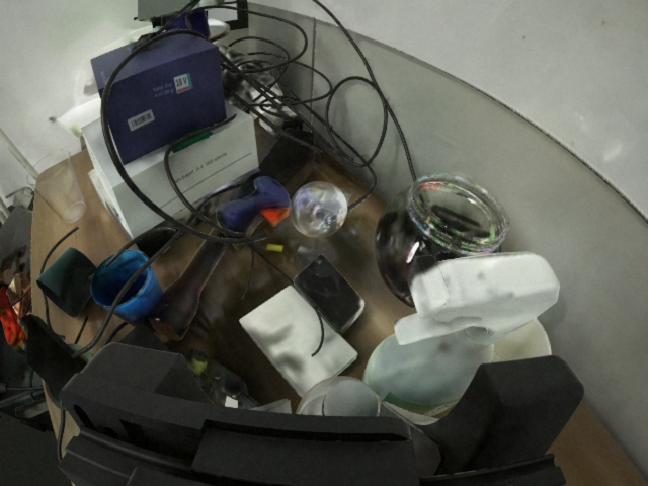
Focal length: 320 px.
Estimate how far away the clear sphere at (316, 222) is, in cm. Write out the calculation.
Actual span: about 5.9 cm
Opposite edges: (295, 226), (346, 218)
Span in pixels = sqrt((346 - 295)^2 + (226 - 218)^2) = 52 px
Distance = focal length * actual span / span in pixels = 320 * 5.9 / 52 = 36.3 cm
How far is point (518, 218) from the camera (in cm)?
37.2
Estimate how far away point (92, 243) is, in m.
0.443
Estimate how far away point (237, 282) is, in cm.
42.0
